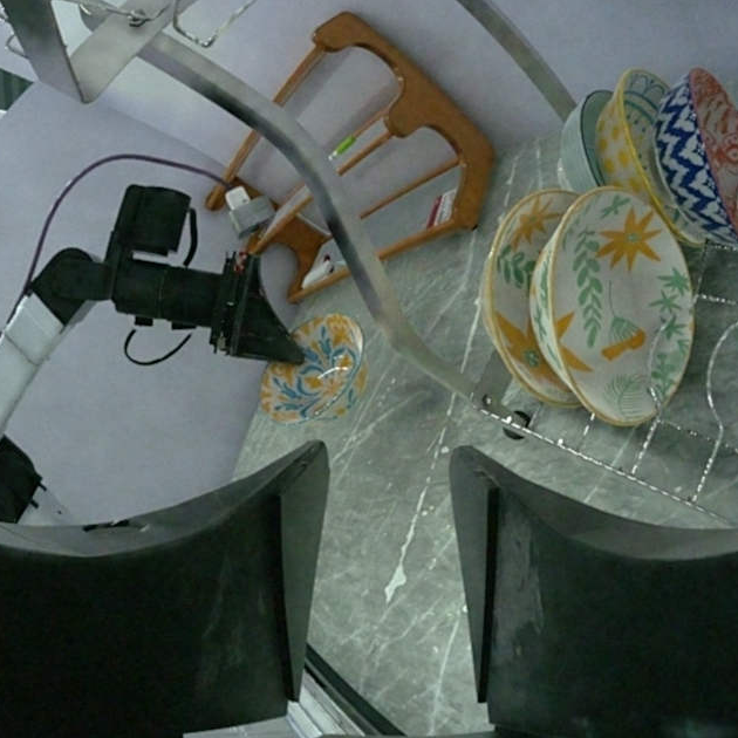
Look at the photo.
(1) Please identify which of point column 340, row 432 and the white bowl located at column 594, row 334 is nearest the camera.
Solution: The white bowl located at column 594, row 334
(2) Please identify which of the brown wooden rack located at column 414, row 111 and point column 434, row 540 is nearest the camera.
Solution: Point column 434, row 540
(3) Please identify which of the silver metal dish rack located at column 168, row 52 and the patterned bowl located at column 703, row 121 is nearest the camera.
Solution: The silver metal dish rack
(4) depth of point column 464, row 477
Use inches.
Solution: 3.5 in
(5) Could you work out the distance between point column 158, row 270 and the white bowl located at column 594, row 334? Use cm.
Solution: 36.4 cm
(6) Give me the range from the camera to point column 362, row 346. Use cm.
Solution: 33.0 cm
